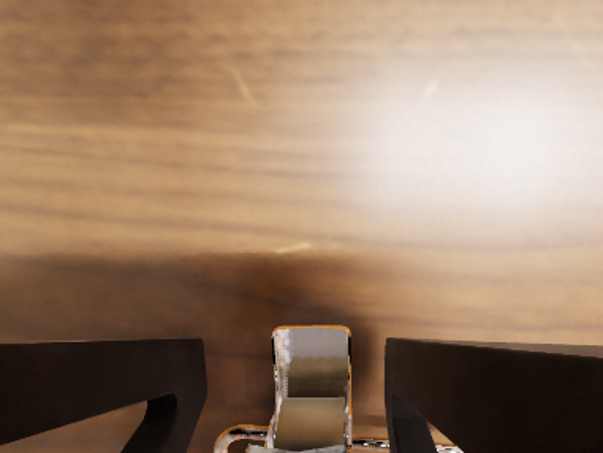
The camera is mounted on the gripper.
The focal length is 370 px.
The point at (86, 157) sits 9.5 centimeters from the camera.
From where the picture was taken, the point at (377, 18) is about 8.3 centimeters away.
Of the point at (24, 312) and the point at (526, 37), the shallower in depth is the point at (526, 37).
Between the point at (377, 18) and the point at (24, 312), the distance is 10.8 centimeters.
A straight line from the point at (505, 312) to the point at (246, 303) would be 6.4 centimeters long.
